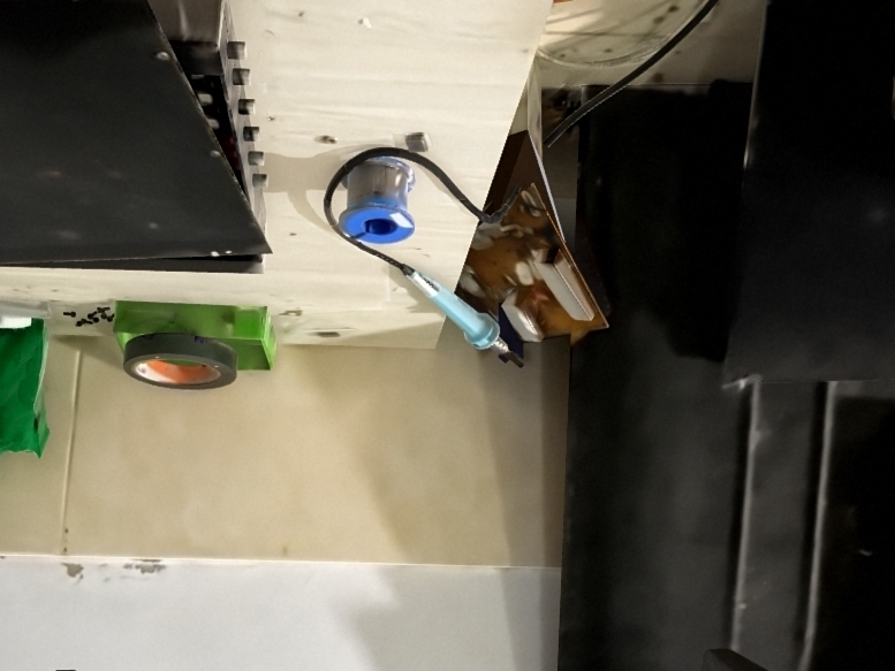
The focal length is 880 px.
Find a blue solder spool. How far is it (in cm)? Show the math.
Pixel: (381, 191)
Edges: (346, 199), (407, 201)
Apparent size = √((407 - 346)² + (201 - 199)²) = 61 px
Actual size ≈ 4.0 cm
Depth = focal length × actual size / apparent size = 880 × 4.0 / 61 = 57.7 cm
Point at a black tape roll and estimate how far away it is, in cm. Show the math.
Pixel: (146, 357)
Edges: (123, 361), (237, 361)
Apparent size = 237 - 123 = 114 px
Actual size ≈ 10.4 cm
Depth = focal length × actual size / apparent size = 880 × 10.4 / 114 = 80.3 cm
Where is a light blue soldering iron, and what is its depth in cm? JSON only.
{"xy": [476, 327], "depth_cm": 76.8}
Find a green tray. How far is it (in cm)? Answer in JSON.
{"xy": [239, 325], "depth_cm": 80.1}
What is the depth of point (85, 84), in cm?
42.4
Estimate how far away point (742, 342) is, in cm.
75.8
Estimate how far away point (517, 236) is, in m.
0.725
